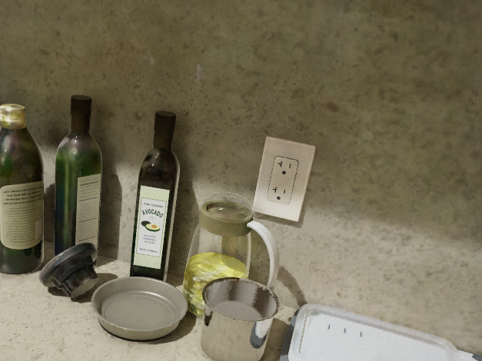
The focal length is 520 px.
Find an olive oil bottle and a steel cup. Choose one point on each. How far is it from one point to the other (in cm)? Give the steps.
Olive oil bottle: pixel (8, 187), depth ≈ 73.2 cm
Steel cup: pixel (237, 310), depth ≈ 73.7 cm
Difference across the image ≈ 36.5 cm
Depth difference = 73.7 − 73.2 = 0.5 cm
Distance = √(difference across the image² + depth difference²) = √(36.5² + 0.5²) = 36.5 cm
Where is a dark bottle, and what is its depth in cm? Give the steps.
Pixel: (151, 179)
Edge pixels: (146, 277), (162, 148)
Span in pixels = √((162 − 146)² + (277 − 148)²) = 130 px
True span ≈ 20.0 cm
Distance = focal length × true span ÷ span in pixels = 520 × 20.0 ÷ 130 = 80.0 cm
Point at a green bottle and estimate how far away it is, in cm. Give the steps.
Pixel: (85, 150)
Edge pixels: (54, 193), (100, 193)
Span in pixels = 100 − 54 = 46 px
True span ≈ 6.9 cm
Distance = focal length × true span ÷ span in pixels = 520 × 6.9 ÷ 46 = 78.0 cm
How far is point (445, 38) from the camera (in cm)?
62.8
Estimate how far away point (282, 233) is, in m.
0.780
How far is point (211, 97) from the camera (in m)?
0.735
